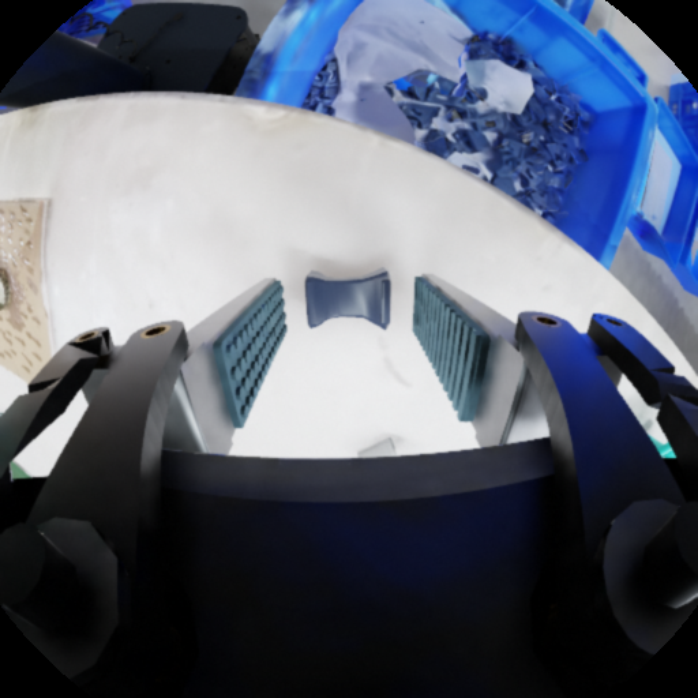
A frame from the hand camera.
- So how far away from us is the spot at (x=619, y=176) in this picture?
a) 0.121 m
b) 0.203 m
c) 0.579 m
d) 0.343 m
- b
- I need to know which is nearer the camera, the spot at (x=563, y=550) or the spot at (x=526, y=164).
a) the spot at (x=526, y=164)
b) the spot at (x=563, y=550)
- b
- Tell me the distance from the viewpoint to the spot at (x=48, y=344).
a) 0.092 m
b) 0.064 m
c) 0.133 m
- c
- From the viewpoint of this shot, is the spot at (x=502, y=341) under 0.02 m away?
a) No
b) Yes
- a
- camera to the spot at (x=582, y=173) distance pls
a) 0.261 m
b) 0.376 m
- a
